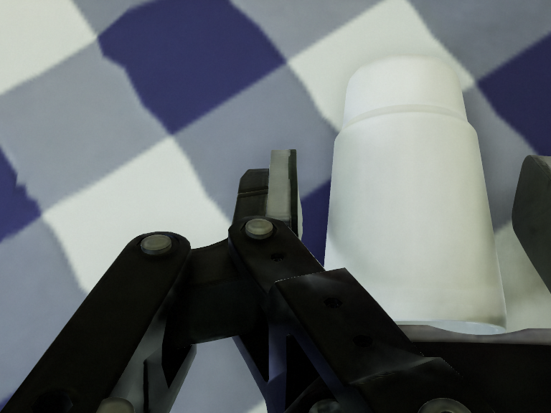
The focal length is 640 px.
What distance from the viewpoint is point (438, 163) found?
150mm

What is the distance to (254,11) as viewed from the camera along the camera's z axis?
0.204 metres

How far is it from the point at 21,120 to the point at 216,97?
0.059 meters

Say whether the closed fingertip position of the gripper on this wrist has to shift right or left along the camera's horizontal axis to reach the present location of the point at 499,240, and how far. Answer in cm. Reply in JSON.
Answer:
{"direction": "right", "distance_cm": 3.1}

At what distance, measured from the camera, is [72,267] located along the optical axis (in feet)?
0.601

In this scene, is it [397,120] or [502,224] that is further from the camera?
[502,224]

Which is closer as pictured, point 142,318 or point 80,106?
point 142,318

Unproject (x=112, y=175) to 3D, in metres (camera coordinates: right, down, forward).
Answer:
(-0.048, -0.009, 0.190)

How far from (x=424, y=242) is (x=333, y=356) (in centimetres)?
6.5

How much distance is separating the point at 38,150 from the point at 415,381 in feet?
0.493

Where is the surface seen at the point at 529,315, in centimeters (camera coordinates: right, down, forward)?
(7.2, 3.1, 18.0)

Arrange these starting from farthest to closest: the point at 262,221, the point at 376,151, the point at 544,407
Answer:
the point at 376,151, the point at 262,221, the point at 544,407

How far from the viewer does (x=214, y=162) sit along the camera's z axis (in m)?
0.191

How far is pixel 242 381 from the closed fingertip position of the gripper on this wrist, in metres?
0.071

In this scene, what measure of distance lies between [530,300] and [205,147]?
10.4 cm

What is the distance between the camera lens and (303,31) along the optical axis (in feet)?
0.664

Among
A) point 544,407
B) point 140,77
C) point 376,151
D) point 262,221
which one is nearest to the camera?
point 544,407

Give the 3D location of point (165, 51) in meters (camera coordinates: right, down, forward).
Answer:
(-0.034, -0.048, 0.200)

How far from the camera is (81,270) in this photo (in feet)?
0.600

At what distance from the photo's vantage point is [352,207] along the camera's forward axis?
0.153 m

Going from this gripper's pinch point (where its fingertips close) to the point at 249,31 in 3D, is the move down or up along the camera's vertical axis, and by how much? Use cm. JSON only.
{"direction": "up", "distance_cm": 4.7}

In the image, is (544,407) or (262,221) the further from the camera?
(262,221)

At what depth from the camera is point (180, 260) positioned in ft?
0.360

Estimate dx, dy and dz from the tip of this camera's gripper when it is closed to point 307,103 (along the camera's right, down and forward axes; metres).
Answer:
(-0.024, -0.024, 0.028)

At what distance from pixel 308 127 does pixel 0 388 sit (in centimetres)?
11.4

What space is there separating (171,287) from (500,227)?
117 mm

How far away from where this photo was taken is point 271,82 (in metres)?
0.198
